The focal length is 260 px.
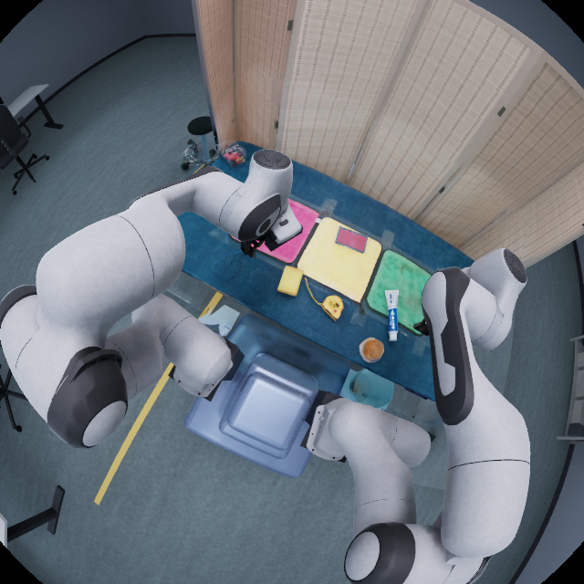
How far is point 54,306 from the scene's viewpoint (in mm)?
165

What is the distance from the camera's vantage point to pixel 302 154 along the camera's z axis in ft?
4.298

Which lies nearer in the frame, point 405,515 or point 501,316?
point 405,515

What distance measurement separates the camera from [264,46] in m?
0.816

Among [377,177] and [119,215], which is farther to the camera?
[377,177]

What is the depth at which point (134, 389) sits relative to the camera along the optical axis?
13.07 inches

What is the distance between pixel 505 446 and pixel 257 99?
1.550 meters

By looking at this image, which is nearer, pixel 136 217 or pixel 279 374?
pixel 136 217

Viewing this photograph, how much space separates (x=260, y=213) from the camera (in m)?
0.434

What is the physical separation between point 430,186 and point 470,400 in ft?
3.962

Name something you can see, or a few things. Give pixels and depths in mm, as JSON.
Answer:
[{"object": "yellow sponge", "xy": [292, 274], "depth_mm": 934}, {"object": "clear bag", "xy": [232, 148], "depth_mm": 1069}, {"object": "yellow tape measure", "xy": [331, 307], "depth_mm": 916}, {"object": "yellow towel", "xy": [360, 274], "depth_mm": 998}, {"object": "stool", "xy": [197, 124], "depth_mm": 1499}]

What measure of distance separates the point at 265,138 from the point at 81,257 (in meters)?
1.327

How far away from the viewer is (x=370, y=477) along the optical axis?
36.6cm

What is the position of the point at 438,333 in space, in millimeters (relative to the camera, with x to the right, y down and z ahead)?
(205, 58, 328)

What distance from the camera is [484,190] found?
1.024 meters

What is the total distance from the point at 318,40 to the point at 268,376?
127.7 cm

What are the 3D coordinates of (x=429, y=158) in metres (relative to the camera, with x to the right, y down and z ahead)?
(0.650, -0.633, 1.025)

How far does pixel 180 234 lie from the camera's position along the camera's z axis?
0.924ft
